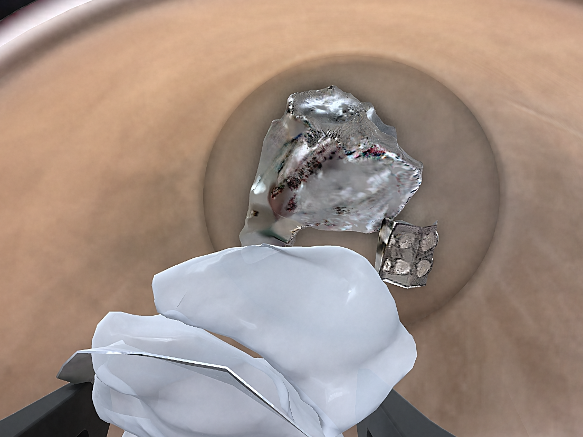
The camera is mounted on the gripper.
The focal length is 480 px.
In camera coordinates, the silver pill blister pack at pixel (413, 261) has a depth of 30.1 cm.
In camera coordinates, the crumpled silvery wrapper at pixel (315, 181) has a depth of 28.8 cm.
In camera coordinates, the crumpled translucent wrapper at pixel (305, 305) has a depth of 9.1 cm.
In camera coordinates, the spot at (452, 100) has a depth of 30.1 cm.
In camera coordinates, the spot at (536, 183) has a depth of 25.6 cm.
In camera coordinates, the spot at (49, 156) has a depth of 13.9 cm.
